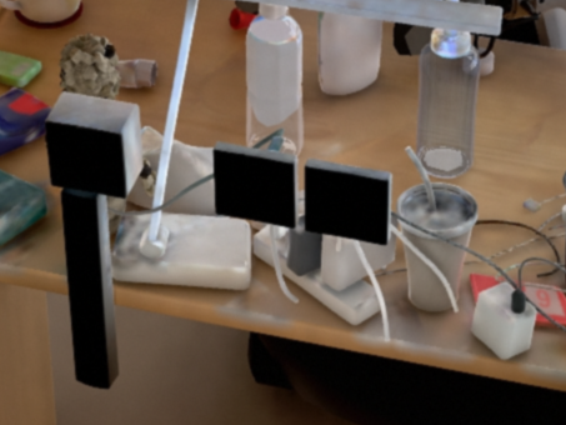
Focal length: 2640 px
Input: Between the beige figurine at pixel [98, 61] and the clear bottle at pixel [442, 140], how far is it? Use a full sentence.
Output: Between the clear bottle at pixel [442, 140] and the beige figurine at pixel [98, 61], the distance is 1.4 ft.
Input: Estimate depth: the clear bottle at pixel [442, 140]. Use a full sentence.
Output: The camera sees the clear bottle at pixel [442, 140] at a depth of 9.5 ft.
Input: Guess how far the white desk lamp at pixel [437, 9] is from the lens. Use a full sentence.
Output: Looking through the camera, the white desk lamp at pixel [437, 9] is about 8.4 ft away.
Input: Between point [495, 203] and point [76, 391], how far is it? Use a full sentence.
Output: In the real scene, point [76, 391] and point [495, 203] are separated by 3.5 ft, point to point.
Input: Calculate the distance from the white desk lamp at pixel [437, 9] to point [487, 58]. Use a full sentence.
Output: The white desk lamp at pixel [437, 9] and point [487, 58] sit about 1.8 ft from each other.
